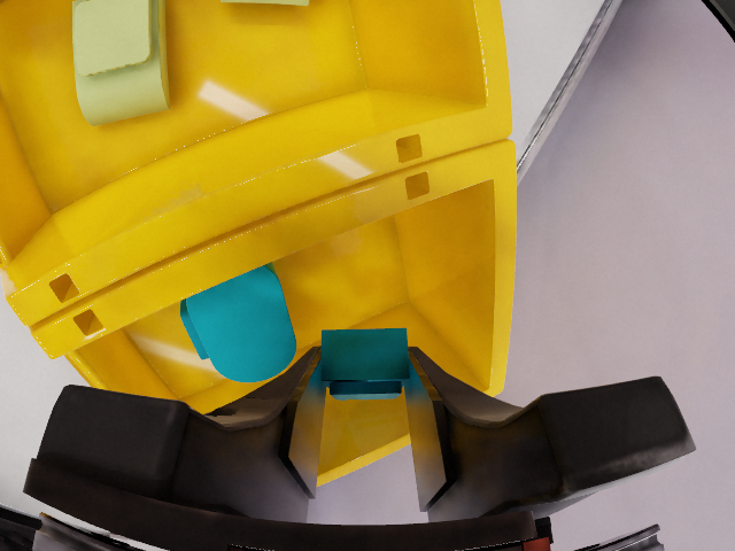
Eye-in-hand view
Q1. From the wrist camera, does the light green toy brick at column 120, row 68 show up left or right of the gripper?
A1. left

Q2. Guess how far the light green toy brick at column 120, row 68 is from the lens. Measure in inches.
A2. 3.4

